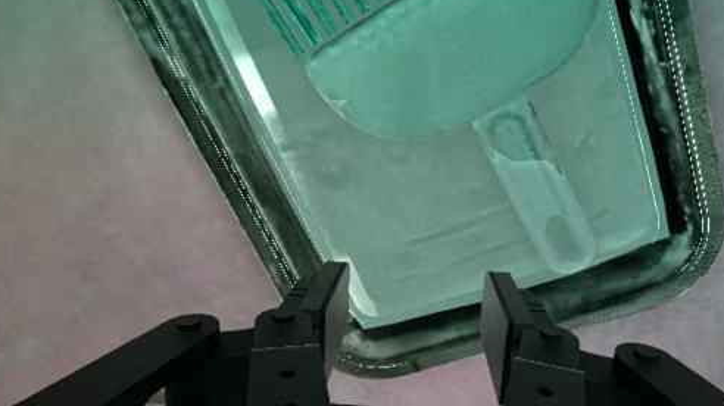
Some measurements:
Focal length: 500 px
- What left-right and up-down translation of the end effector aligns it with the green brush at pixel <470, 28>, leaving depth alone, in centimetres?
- 1.9 cm to the right; 8.4 cm up
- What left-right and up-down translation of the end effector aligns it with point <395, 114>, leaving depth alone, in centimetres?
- 0.9 cm to the left; 5.2 cm up
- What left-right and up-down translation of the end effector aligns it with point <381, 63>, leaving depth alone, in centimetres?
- 1.4 cm to the left; 7.1 cm up
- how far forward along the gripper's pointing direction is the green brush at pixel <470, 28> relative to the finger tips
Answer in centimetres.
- ~5.7 cm
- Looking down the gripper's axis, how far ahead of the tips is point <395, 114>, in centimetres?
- ~6.0 cm
